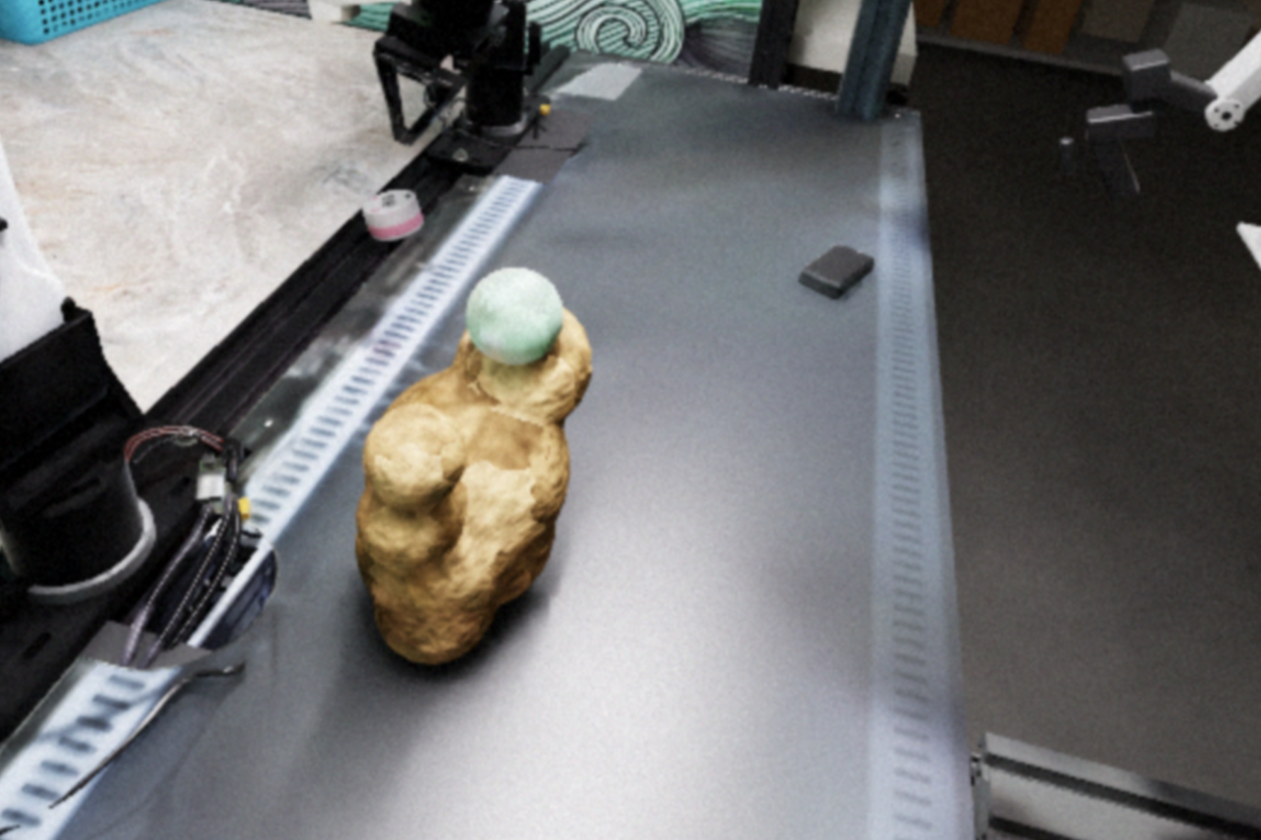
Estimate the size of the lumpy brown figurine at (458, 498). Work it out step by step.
True size ≈ 19.2 cm
Opposite edges: (425, 661), (507, 267)
Size in pixels = sqrt((507 - 425)^2 + (661 - 267)^2) = 402 px
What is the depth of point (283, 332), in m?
0.70
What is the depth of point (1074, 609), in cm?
150.4
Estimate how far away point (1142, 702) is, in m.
1.37
